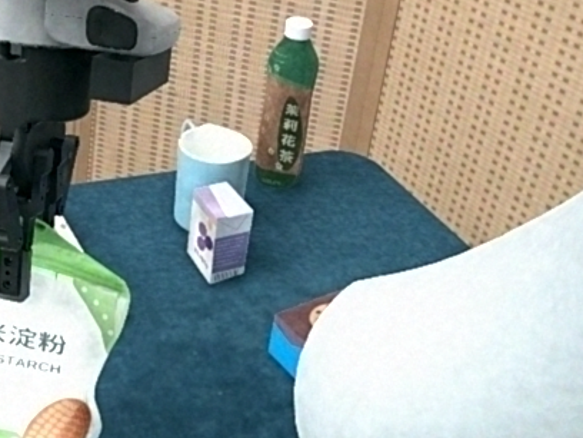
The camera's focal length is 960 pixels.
To pick up the drink bottle at (x=287, y=118), how wide is it across? Answer: 5.8 centimetres
So how far away from us is the drink bottle at (x=287, y=118) in this picture? Answer: 116.3 centimetres
Length of the drink bottle at (x=287, y=118) (longest side)? Answer: 19.2 centimetres
